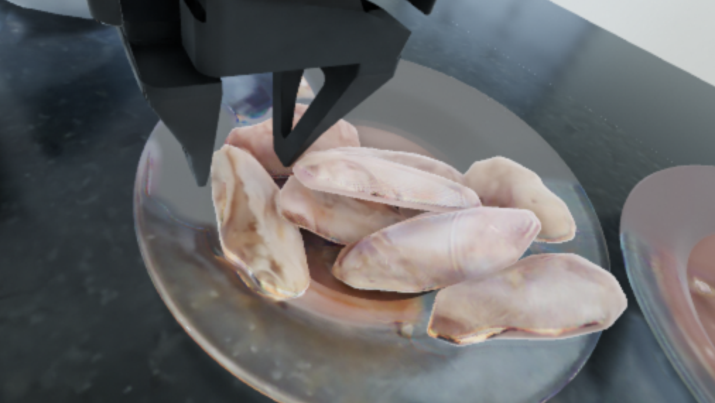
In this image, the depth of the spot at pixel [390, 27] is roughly five inches.
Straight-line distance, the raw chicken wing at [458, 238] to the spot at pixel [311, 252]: three inches.
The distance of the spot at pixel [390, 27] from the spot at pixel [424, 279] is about four inches.
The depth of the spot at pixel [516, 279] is seven inches.
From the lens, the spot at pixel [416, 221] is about seven inches away.
